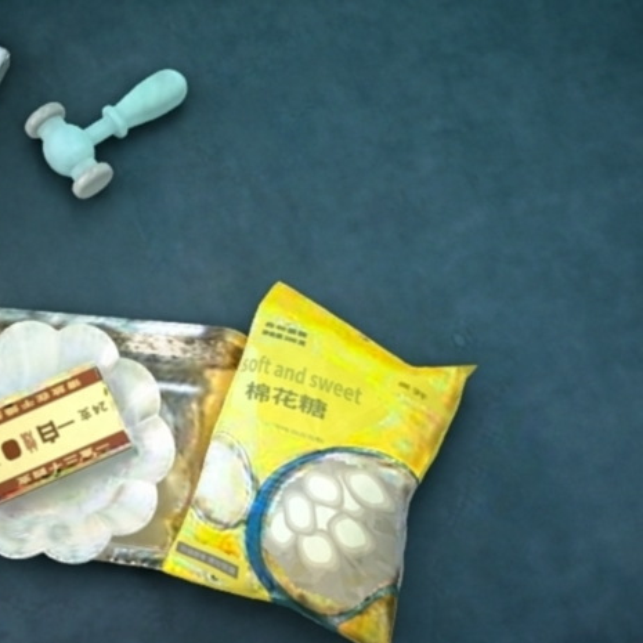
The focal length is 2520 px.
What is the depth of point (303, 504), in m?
1.761
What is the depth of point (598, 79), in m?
1.964
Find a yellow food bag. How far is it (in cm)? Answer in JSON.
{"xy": [309, 436], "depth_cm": 177.7}
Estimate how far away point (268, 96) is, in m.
1.943
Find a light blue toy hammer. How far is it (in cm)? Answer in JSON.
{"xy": [75, 147], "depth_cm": 187.8}
